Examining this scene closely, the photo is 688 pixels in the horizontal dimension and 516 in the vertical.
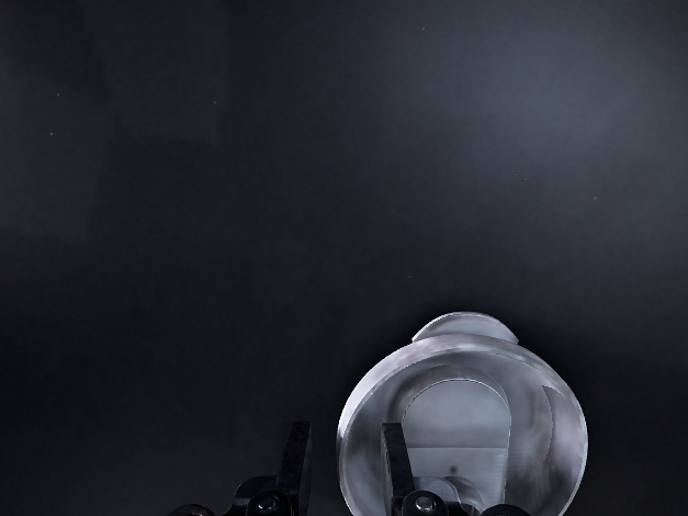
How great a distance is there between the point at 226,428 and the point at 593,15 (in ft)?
0.631

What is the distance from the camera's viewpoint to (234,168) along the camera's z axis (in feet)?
0.510

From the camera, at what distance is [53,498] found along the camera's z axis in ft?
0.599

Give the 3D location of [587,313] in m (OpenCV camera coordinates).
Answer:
(0.089, 0.020, 0.167)

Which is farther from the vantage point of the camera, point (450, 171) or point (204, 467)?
point (204, 467)

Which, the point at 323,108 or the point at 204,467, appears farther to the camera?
the point at 204,467

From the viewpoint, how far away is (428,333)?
15.9 centimetres

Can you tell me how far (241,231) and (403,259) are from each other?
0.058 metres

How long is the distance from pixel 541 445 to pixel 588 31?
14.7 centimetres

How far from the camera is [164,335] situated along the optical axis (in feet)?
0.551

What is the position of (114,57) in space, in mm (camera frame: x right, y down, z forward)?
(-74, -65, 148)

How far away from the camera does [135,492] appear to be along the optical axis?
18.2 centimetres

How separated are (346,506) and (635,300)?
13.6cm

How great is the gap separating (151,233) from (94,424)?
79 millimetres

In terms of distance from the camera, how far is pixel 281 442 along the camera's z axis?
0.178 metres

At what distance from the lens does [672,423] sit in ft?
0.580

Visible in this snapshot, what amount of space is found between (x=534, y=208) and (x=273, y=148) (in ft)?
0.303

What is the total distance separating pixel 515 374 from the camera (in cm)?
17.0

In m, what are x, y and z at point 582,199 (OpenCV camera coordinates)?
(0.082, -0.020, 0.158)

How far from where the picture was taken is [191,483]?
181 millimetres
